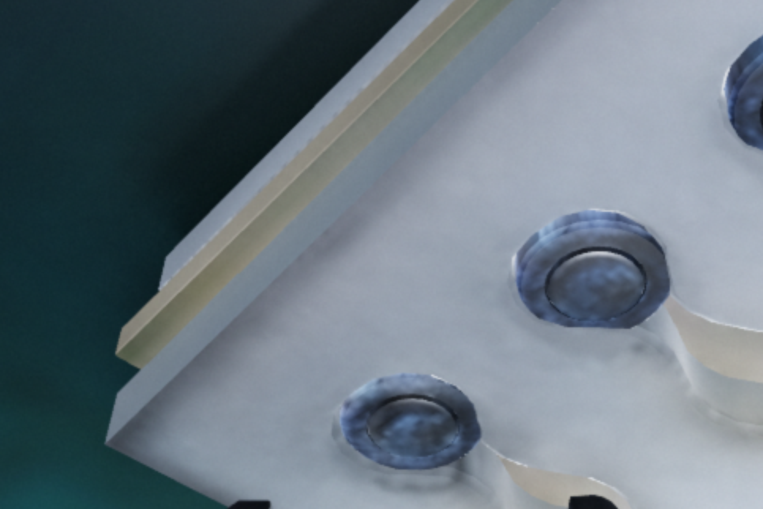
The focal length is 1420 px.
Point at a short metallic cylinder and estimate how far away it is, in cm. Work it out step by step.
Position in the image: (422, 438)
Edge pixels: (339, 421), (477, 421)
Size in the image = 477 - 339 = 138 px
Physical size ≈ 1.2 cm
Distance from the camera = focal length · physical size / size in the image = 1420 · 1.2 / 138 = 12.3 cm
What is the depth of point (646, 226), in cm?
10.8
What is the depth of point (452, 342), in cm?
11.4
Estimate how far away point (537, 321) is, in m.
0.113
